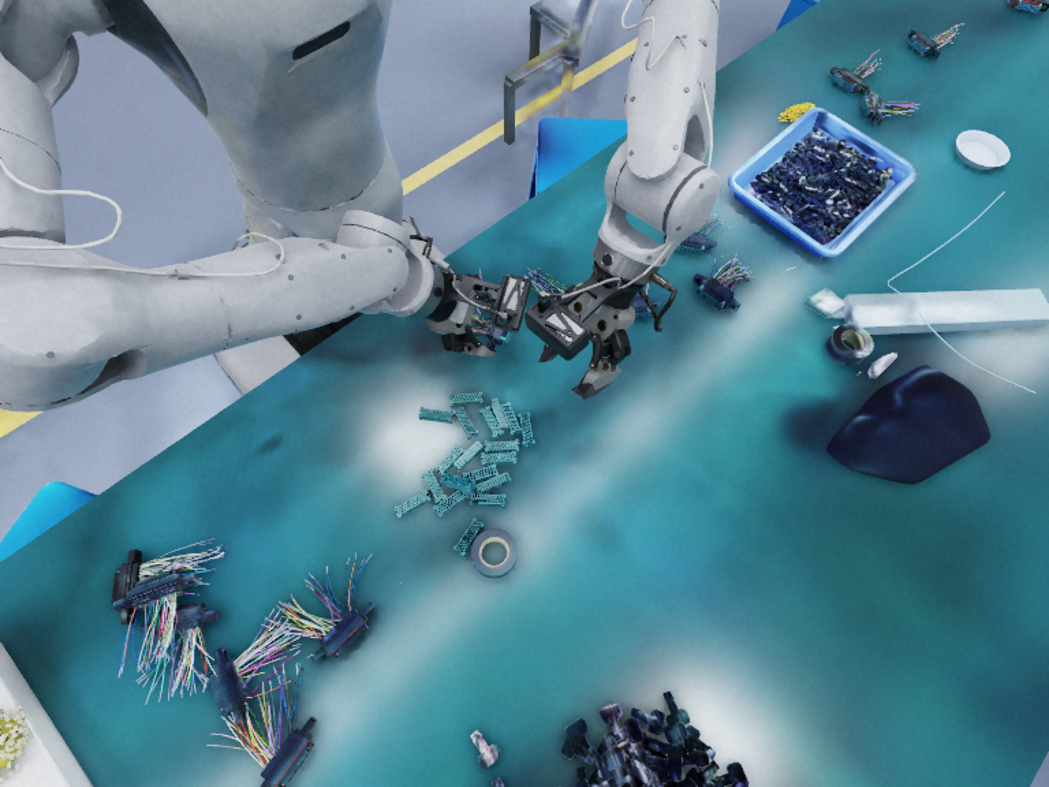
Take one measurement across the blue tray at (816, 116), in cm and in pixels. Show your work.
Actual size ≈ 25.6 cm
Edges: (778, 134), (868, 226)
Size in the image = √((868 - 778)² + (226 - 134)²) = 129 px
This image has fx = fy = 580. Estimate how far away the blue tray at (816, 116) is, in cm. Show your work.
Distance = focal length × actual size / size in the image = 580 × 25.6 / 129 = 115.1 cm
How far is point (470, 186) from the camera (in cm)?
207.7
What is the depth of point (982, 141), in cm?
118.8
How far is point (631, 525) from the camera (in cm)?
81.8
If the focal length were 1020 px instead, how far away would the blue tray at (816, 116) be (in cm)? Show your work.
Distance = focal length × actual size / size in the image = 1020 × 25.6 / 129 = 202.4 cm
